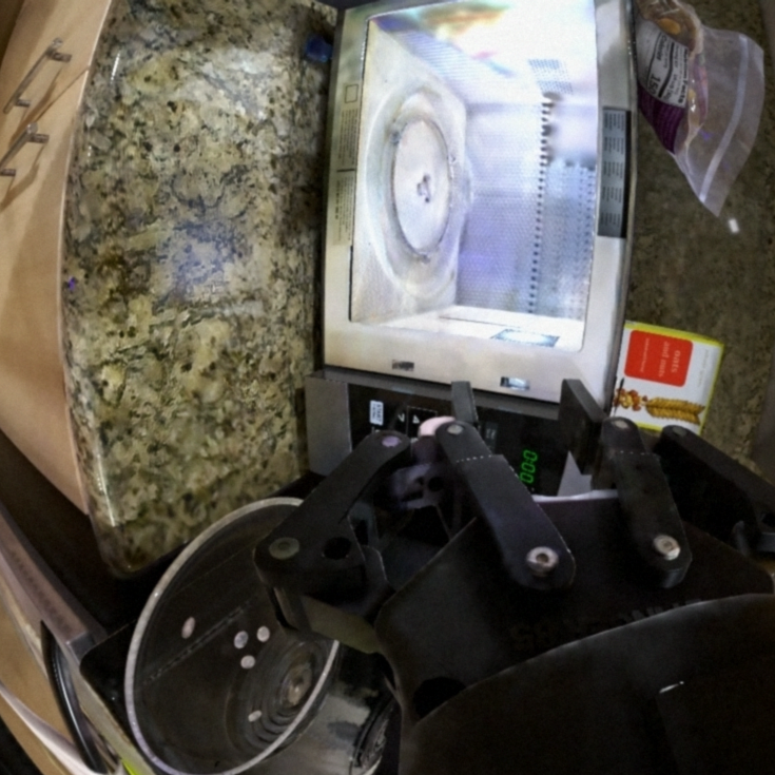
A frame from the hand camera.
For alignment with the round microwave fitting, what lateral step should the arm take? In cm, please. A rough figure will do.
left 7 cm

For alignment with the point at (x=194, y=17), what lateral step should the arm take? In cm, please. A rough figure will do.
left 20 cm

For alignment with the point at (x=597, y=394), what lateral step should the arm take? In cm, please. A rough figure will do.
right 10 cm

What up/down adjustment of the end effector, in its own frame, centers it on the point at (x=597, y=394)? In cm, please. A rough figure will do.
down 6 cm

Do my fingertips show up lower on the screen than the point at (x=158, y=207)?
yes

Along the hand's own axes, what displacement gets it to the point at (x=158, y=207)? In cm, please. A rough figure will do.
left 21 cm; up 9 cm; forward 10 cm

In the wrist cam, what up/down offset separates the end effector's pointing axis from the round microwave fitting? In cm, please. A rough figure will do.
up 15 cm

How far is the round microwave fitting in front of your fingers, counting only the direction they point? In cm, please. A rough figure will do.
29 cm

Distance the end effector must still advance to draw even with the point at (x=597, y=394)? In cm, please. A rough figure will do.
13 cm

